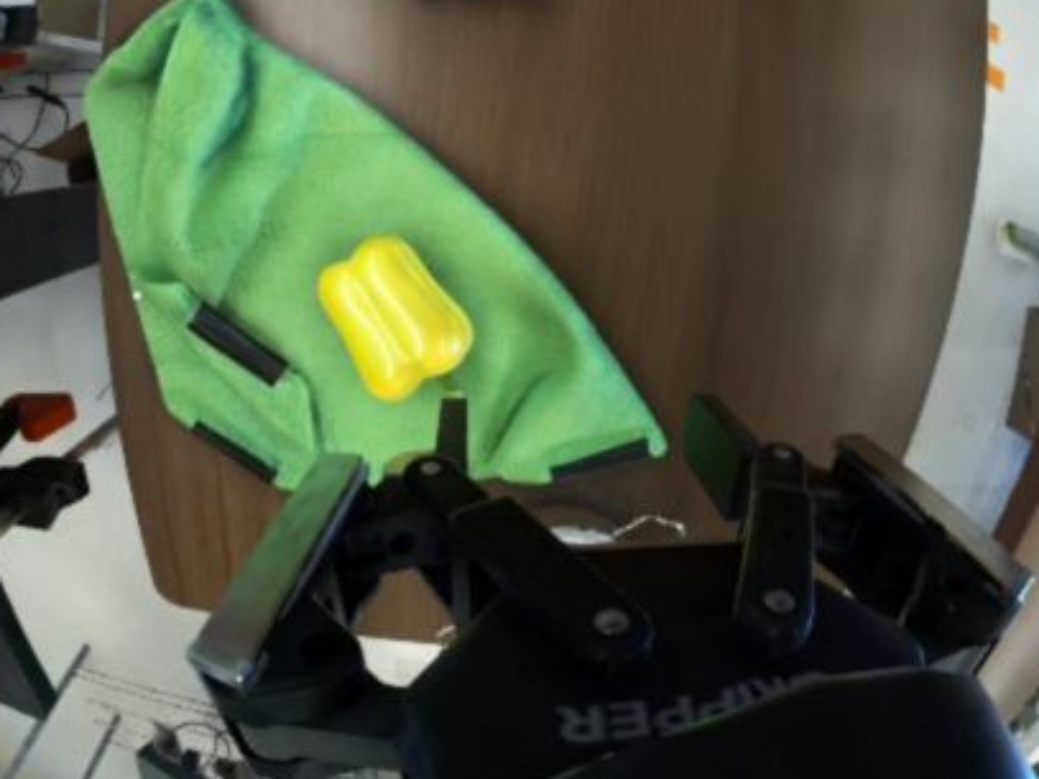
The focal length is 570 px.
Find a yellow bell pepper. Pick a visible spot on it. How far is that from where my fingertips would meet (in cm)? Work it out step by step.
Where the fingertips would meet: at (576, 415), depth ≈ 16.9 cm
Yellow bell pepper: at (430, 335), depth ≈ 19.8 cm
Forward = object depth − fingertip depth = 19.8 − 16.9 = 2.9 cm
Right of the fingertips ≈ -4.5 cm
Down from the fingertips ≈ -2.8 cm
Straight-line distance = √(forward² + right² + down²) = √(2.9² + (-4.5)² + (-2.8)²) = 6.0 cm
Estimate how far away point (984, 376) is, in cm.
95.7
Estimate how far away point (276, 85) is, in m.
0.190
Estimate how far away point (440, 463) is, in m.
0.120
